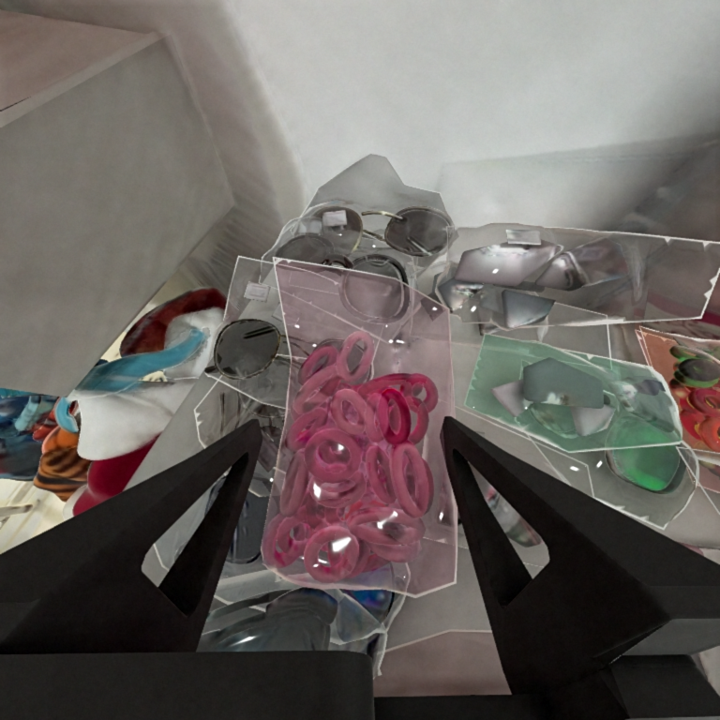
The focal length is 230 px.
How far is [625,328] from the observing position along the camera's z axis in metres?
0.208

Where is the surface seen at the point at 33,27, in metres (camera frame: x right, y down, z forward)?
(-0.229, -0.233, 0.161)

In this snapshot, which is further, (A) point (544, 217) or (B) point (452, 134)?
(A) point (544, 217)

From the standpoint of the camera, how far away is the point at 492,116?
0.466 feet

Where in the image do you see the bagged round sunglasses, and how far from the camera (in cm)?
[416, 219], 16.9 cm

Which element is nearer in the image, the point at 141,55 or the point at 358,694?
the point at 358,694

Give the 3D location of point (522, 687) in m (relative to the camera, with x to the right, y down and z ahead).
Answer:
(0.044, 0.089, 0.062)

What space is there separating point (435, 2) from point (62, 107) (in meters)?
0.201

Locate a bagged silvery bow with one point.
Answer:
(623,268)

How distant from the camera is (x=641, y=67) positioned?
0.112 meters

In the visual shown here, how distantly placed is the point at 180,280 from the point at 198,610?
58.0 centimetres

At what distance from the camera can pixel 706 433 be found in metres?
0.141

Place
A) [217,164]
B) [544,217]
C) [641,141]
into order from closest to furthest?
[641,141] → [544,217] → [217,164]

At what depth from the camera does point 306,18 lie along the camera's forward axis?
0.435 feet

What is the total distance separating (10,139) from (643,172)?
345 millimetres

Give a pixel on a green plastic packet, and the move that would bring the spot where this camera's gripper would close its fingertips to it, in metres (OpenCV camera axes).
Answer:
[577, 382], offset (0.131, -0.019, 0.021)

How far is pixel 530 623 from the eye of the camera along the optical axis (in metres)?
0.060

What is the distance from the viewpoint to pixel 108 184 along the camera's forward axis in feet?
0.488

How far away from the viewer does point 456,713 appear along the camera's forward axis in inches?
2.08

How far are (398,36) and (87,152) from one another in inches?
7.53
